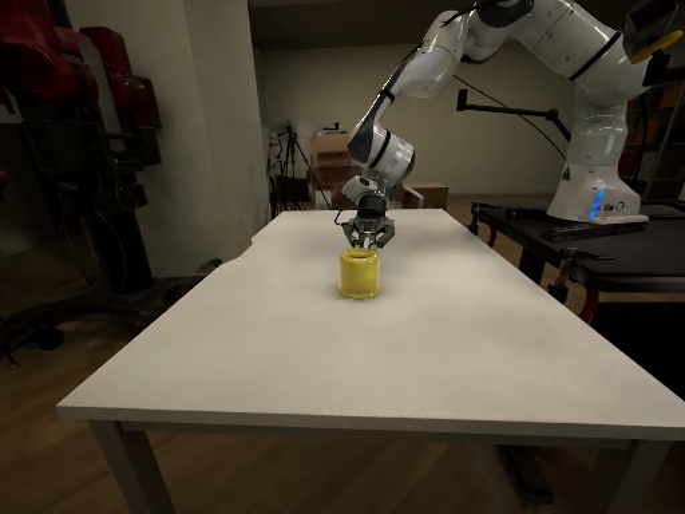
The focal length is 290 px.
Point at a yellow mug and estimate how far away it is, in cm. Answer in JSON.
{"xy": [360, 272], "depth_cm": 59.6}
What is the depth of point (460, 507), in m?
0.885
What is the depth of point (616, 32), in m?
0.633
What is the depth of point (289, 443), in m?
1.086
